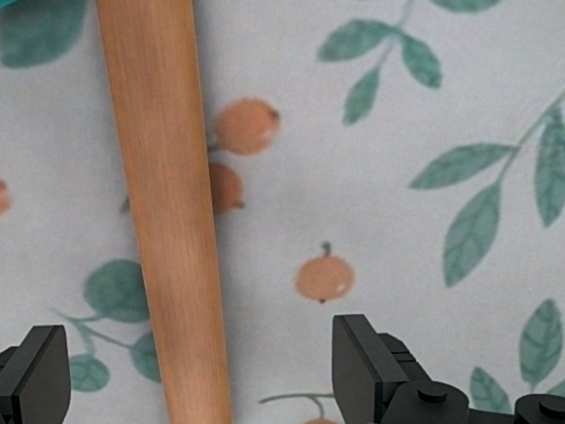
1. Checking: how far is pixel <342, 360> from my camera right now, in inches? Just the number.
5.7
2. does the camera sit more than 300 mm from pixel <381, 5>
No.
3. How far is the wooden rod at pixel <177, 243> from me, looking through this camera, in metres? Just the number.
0.200
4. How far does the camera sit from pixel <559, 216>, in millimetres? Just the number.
247
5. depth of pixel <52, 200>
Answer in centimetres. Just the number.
21.3
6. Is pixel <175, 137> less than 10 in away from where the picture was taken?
Yes.
